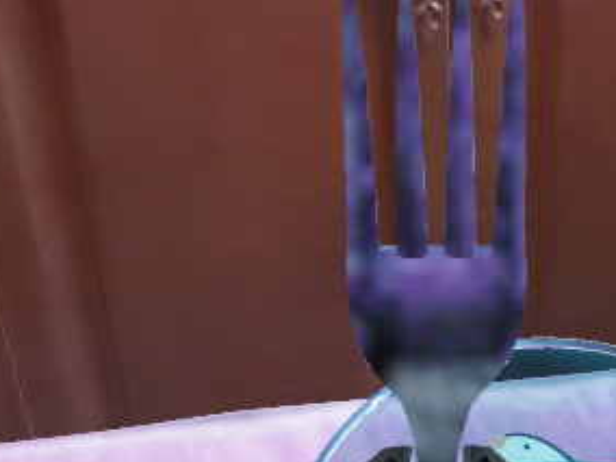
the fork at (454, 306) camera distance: 15.0 cm
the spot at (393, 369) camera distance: 15.4 cm
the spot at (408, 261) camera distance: 14.7 cm
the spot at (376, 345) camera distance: 15.3 cm
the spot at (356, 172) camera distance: 14.0 cm
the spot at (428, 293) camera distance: 15.0 cm
